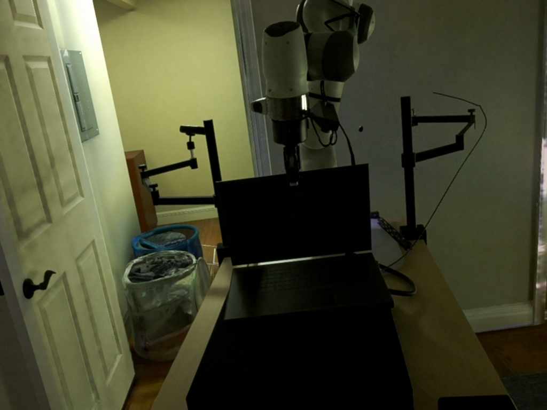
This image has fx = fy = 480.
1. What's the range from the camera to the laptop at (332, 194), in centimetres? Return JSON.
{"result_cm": 108.5}
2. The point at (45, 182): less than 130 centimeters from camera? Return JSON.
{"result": false}
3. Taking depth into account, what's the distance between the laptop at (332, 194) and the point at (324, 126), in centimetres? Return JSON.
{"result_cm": 18.9}
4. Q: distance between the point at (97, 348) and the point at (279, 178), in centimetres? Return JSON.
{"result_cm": 141.3}
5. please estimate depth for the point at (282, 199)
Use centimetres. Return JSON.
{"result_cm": 108.9}
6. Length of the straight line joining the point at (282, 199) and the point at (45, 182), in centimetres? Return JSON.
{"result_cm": 109.0}
